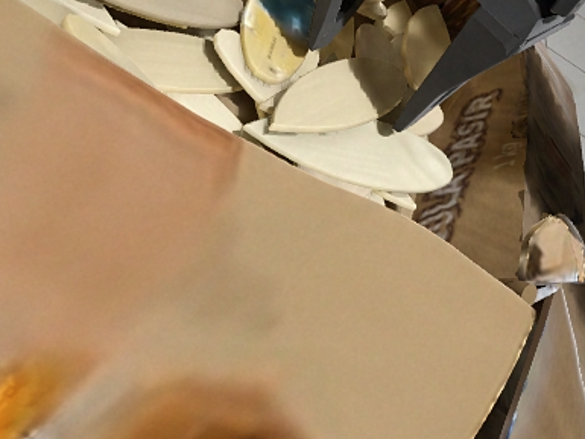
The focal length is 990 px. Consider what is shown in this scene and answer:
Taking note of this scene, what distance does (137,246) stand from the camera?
233mm

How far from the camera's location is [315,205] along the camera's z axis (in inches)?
9.64

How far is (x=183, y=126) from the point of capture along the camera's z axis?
236 millimetres

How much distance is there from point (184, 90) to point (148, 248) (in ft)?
0.561

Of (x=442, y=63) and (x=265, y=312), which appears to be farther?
(x=442, y=63)

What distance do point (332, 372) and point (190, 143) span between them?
6.5 centimetres

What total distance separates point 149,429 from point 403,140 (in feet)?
0.704

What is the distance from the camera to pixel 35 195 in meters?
0.227

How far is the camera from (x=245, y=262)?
0.784ft

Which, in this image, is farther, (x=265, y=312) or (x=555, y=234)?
(x=555, y=234)

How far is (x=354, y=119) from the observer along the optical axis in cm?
39.7

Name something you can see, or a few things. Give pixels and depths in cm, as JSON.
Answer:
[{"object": "surfboard", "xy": [328, 101], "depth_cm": 39.7}]

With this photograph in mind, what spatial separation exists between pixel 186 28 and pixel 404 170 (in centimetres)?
10.6

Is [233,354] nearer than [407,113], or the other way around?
[233,354]

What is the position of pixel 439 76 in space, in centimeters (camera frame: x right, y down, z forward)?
(5.5, -5.3, 36.6)

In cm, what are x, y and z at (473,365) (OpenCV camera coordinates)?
(4.8, 3.8, 25.8)

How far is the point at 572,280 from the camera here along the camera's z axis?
11.51 inches

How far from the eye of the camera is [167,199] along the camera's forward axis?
0.234m
